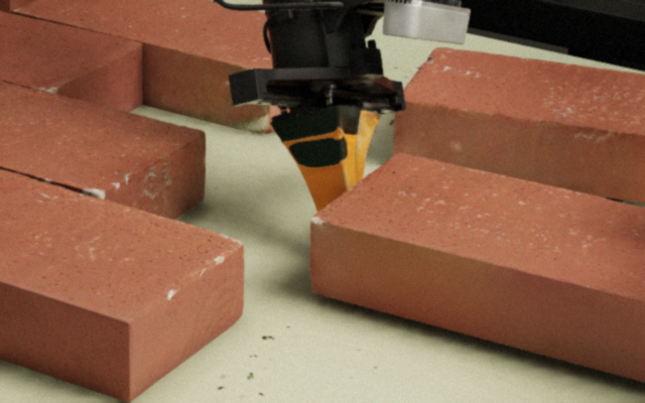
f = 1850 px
Less than 180 cm from the camera: is that where the red brick @ column 532, row 242 is? Format: JSON
Answer:
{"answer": true}
Work out how much farther point column 95, row 5 lies from the camera than point column 6, row 274 does. (in cm) Round it. Format: JSON
Answer:
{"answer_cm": 42}
distance from camera to point column 137, row 151? (in cm) Round it. Format: JSON
Answer:
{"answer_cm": 119}
What's the camera's distance to point column 316, row 174? (in cm) Round it. Format: JSON
Answer:
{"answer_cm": 115}
Quick sanity check: point column 48, row 123 more than 260 cm out from the camera? Format: JSON
Answer:
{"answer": false}
What's the camera depth reading for point column 487, row 214? (in cm) Round it. Format: JSON
Answer:
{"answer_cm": 110}
Estimate depth: point column 300, row 249. (in cm) Round it. Format: JSON
Answer:
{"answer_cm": 118}
